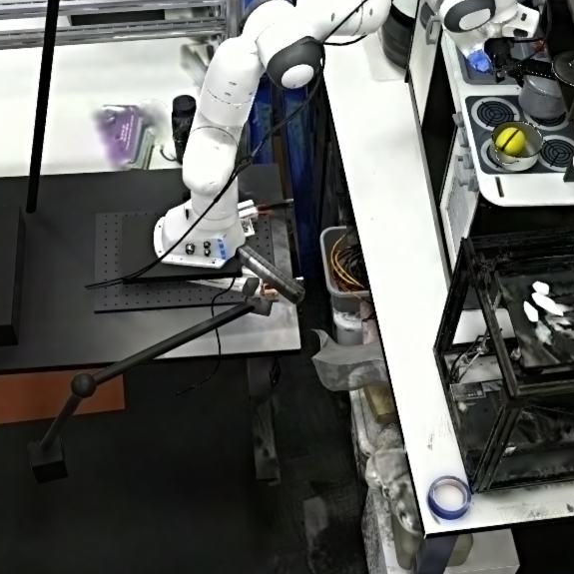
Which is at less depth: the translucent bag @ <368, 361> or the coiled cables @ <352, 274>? translucent bag
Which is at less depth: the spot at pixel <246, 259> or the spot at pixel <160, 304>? spot at pixel <246, 259>
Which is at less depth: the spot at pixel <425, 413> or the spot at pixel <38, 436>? spot at pixel <425, 413>
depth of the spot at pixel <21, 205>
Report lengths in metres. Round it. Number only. 2.8
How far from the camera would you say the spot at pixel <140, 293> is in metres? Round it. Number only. 2.6
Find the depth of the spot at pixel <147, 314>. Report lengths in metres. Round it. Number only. 2.6
